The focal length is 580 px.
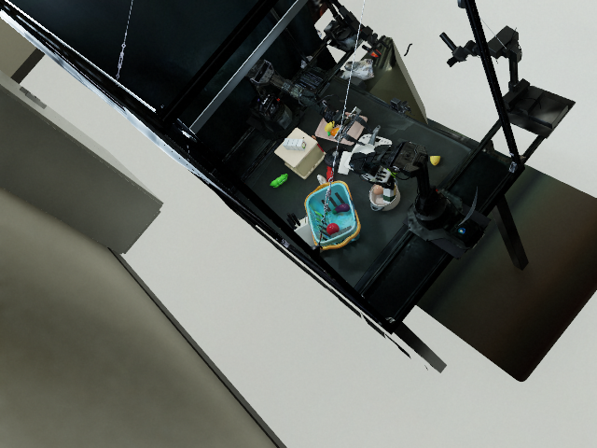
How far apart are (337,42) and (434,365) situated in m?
1.563

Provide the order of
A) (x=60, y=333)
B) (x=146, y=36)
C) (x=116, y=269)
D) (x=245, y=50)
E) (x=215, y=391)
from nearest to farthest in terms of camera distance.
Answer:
(x=60, y=333) → (x=146, y=36) → (x=245, y=50) → (x=215, y=391) → (x=116, y=269)

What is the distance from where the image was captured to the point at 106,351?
88.86 inches

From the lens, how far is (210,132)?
2683mm

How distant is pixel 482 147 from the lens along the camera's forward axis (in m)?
2.204

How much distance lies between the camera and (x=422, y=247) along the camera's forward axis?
214.4 centimetres

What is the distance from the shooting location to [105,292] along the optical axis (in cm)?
296.1

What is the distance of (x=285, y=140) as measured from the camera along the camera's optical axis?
248.6cm

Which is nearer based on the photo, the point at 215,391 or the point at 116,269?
the point at 215,391

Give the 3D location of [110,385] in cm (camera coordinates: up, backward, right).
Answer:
(-55.5, -200.6, -64.8)

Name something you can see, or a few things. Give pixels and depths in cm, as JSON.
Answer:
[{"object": "black toy pot lid", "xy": [329, 158], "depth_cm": 248.9}]

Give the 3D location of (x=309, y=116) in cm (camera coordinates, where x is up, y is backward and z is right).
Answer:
(49.9, -269.3, 5.0)

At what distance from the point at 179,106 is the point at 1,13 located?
41.42 inches

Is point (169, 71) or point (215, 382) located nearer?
point (169, 71)

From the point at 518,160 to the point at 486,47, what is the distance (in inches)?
23.70

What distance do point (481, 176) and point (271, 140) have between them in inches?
38.83

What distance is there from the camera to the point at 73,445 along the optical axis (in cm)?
150.4

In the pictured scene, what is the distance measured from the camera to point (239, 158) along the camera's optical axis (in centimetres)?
278.3
